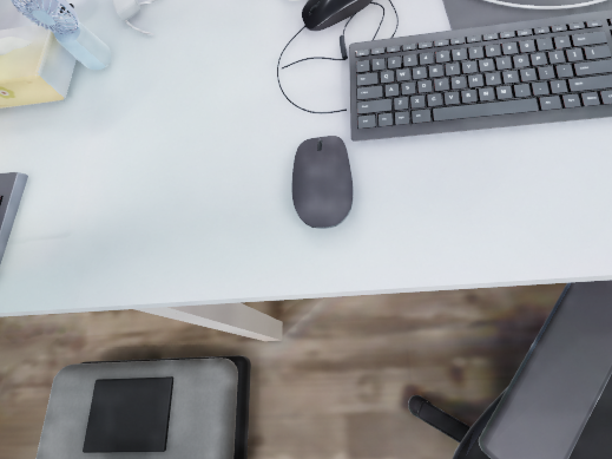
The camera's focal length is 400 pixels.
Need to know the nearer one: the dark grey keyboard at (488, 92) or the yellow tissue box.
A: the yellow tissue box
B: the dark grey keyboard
B
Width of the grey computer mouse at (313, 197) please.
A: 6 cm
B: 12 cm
A
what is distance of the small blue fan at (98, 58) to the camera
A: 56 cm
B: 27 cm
A
